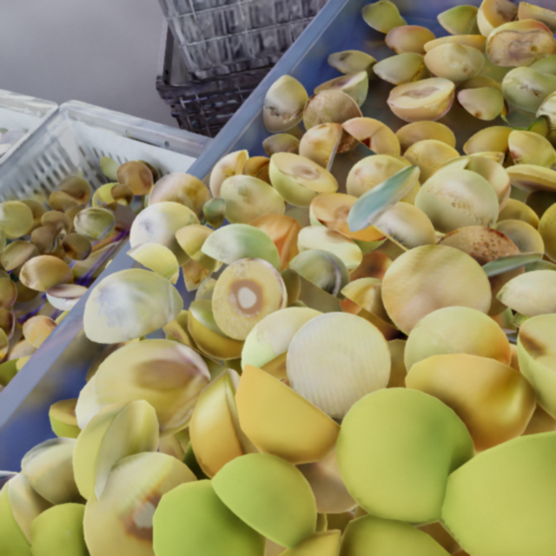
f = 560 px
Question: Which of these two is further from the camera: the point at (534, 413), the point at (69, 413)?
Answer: the point at (69, 413)

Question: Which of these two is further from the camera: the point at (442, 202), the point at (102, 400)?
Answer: the point at (442, 202)

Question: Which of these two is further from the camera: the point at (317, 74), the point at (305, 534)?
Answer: the point at (317, 74)

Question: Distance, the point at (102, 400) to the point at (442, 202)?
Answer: 24.5cm

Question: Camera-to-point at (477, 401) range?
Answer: 22.6cm

